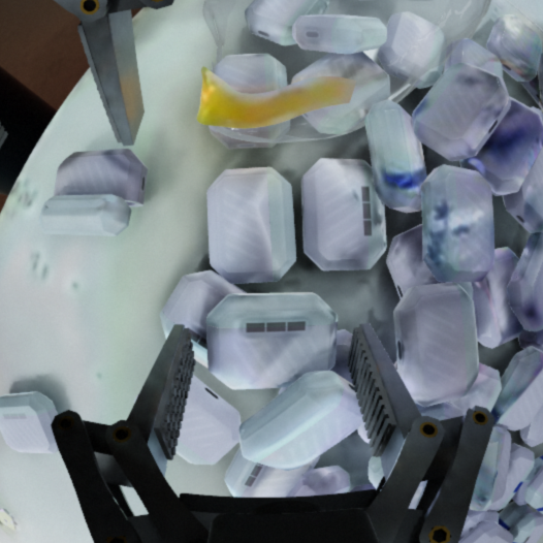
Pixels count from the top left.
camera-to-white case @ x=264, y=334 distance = 133 millimeters
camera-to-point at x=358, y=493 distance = 69 millimeters
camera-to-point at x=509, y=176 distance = 130 millimeters
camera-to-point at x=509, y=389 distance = 157 millimeters
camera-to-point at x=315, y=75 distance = 151 millimeters
